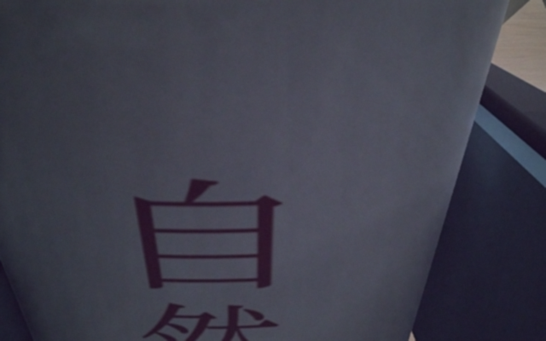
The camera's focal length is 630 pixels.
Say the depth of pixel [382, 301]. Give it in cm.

In camera coordinates, pixel [382, 301] has a depth of 5.4 cm.

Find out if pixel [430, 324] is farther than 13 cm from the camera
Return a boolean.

false

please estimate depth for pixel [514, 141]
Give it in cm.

Along the camera's viewing axis, pixel [514, 141] is 4.6 cm out.

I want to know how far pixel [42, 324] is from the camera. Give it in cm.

Along the camera's viewing axis, pixel [42, 324] is 5.5 cm out.

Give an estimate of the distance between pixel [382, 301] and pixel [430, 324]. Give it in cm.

Pixel [382, 301] and pixel [430, 324] sit about 1.2 cm from each other.

